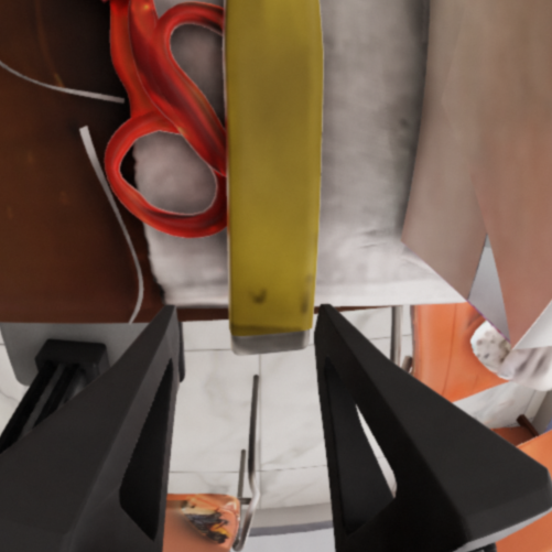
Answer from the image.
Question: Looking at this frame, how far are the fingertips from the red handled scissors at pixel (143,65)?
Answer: 8 centimetres

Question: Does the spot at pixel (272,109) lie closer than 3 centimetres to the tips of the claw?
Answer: no

